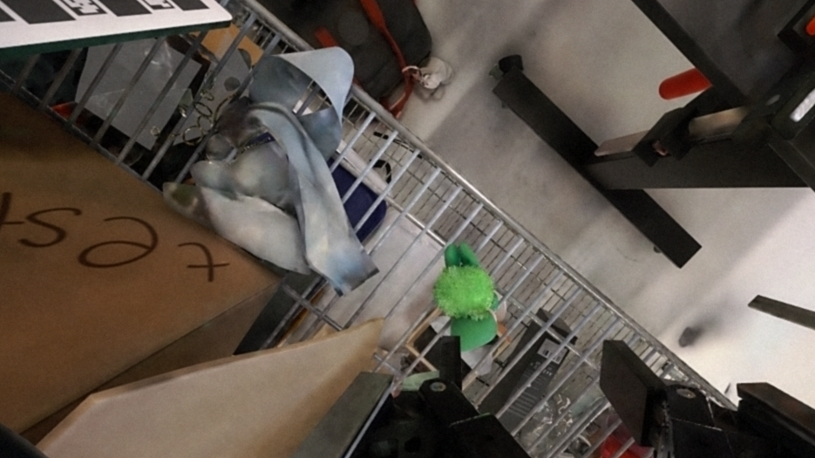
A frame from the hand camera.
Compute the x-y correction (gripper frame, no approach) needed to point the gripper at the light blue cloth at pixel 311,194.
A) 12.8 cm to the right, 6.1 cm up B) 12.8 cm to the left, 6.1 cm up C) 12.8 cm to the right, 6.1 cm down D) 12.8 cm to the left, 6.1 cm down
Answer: B
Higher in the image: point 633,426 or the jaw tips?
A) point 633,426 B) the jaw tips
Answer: B
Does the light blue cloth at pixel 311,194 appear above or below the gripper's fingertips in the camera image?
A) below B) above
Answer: B
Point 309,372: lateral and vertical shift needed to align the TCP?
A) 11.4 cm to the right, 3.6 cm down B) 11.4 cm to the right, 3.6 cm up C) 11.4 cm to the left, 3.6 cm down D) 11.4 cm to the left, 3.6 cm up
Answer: C
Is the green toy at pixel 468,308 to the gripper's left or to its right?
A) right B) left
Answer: B
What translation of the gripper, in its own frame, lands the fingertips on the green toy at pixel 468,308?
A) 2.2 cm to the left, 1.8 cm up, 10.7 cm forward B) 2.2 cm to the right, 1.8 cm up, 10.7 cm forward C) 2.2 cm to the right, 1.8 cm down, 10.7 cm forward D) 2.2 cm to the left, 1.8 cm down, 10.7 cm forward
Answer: D
